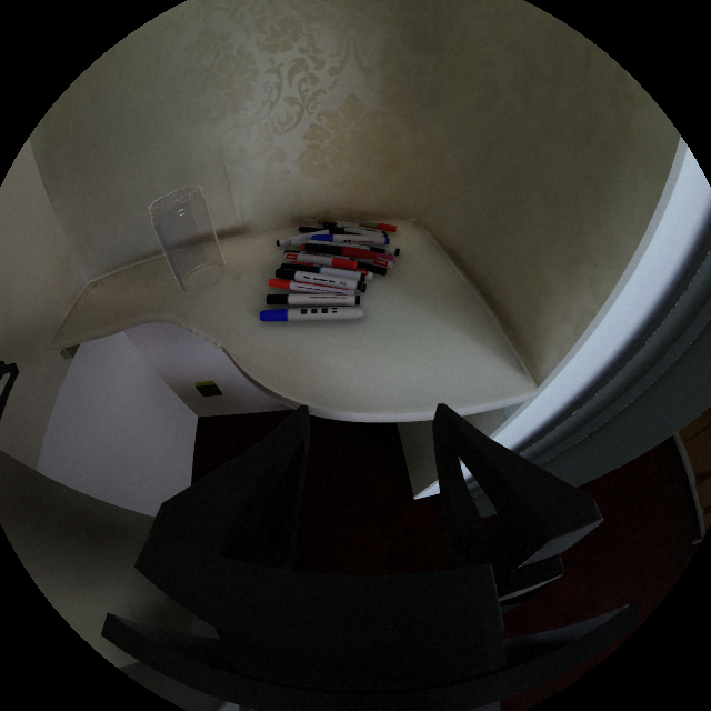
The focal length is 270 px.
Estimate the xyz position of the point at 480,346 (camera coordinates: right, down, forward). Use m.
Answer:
(0.170, -0.013, 0.342)

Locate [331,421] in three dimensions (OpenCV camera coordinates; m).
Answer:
(-0.109, 0.301, 1.207)

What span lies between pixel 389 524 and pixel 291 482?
3.425 ft

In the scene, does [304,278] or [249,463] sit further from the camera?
[304,278]

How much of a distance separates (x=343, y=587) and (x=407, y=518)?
1.109 meters

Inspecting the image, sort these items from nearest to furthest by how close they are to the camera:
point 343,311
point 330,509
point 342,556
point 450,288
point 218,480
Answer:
1. point 218,480
2. point 343,311
3. point 450,288
4. point 342,556
5. point 330,509

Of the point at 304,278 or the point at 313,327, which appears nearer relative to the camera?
the point at 313,327

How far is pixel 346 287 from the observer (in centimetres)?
38.5

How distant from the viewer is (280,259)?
0.471 metres

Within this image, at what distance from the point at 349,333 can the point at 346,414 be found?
0.113 metres

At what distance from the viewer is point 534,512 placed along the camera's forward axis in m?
0.040

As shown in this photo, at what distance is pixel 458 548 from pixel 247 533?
73 millimetres

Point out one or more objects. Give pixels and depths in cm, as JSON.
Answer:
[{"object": "black capped white marker", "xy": [343, 298], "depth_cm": 37.6}, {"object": "clear jar", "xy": [184, 220], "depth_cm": 31.4}]

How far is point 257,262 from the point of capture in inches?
18.41

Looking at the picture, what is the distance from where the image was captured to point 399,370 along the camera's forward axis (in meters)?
0.318

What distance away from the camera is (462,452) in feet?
0.262

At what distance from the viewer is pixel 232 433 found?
115.1cm

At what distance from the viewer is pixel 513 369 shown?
31.8 cm
